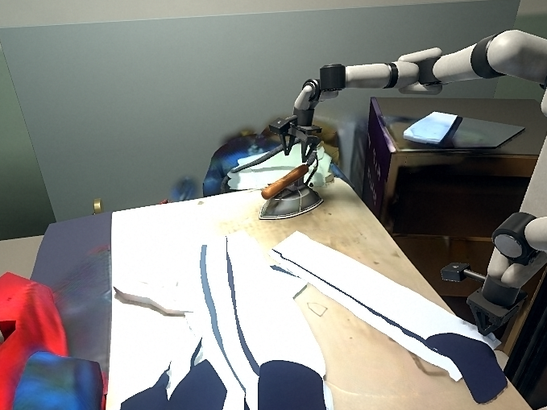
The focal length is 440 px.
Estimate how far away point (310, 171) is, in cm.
148.3
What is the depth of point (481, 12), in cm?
171.1
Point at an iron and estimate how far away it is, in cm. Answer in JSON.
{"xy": [287, 195], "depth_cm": 128.1}
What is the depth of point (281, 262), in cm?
109.4
